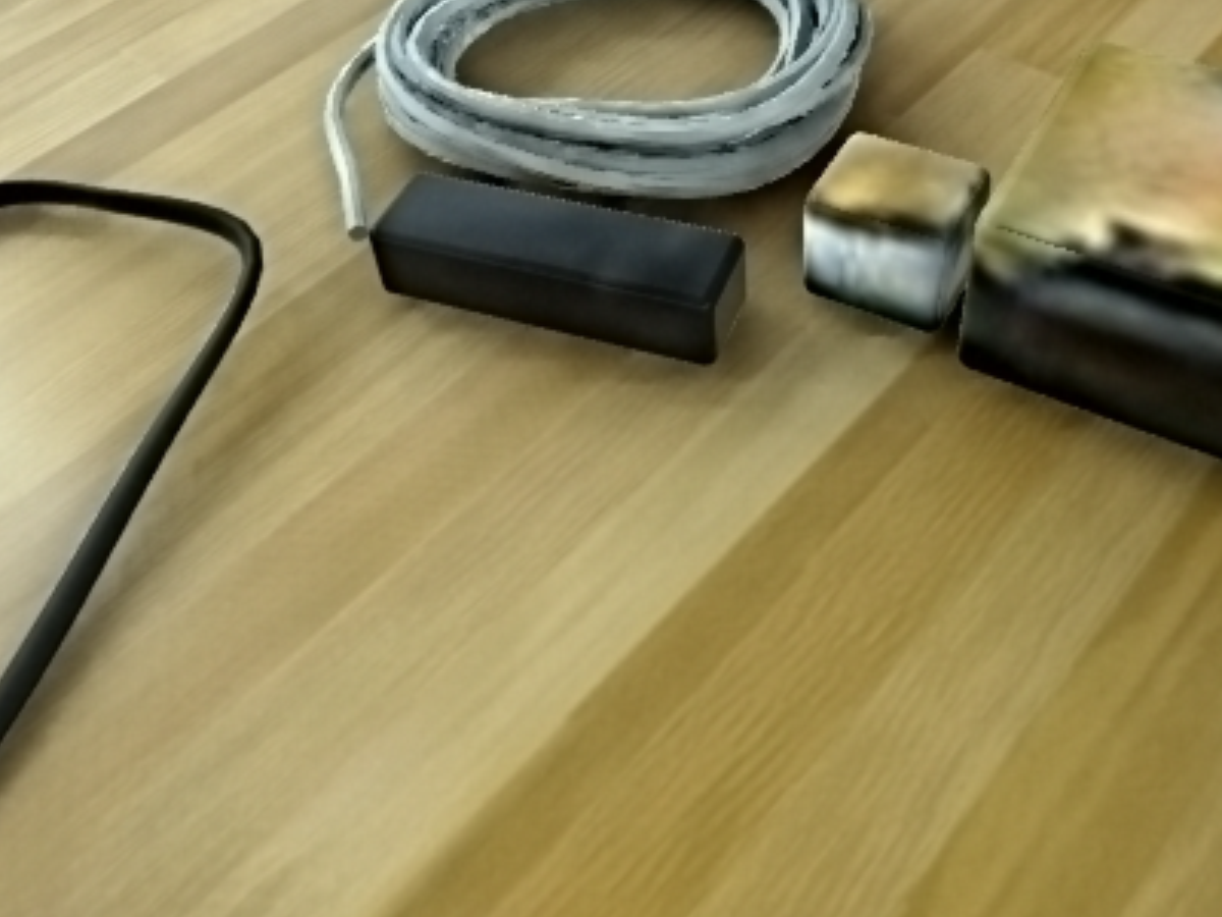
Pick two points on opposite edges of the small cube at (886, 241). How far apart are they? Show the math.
True span ≈ 3.8 cm
Endpoints: (867, 311), (912, 147)
Span in pixels = √((912 - 867)² + (311 - 147)²) = 170 px
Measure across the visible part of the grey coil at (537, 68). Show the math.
True span ≈ 15.1 cm
Endpoints: (327, 95), (873, 27)
Span in pixels = √((873 - 327)² + (95 - 27)²) = 550 px
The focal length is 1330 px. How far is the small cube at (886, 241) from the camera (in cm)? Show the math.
Depth = focal length · true span / span in pixels = 1330 · 3.8 / 170 = 29.7 cm
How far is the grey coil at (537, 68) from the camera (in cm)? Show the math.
Depth = focal length · true span / span in pixels = 1330 · 15.1 / 550 = 36.5 cm
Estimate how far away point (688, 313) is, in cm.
28.9
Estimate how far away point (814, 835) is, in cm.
22.6
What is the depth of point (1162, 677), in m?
0.240
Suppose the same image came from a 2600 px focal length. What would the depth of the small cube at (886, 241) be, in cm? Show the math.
Depth = focal length · true span / span in pixels = 2600 · 3.8 / 170 = 58.1 cm
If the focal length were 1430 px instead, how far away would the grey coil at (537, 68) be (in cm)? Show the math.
Depth = focal length · true span / span in pixels = 1430 · 15.1 / 550 = 39.3 cm
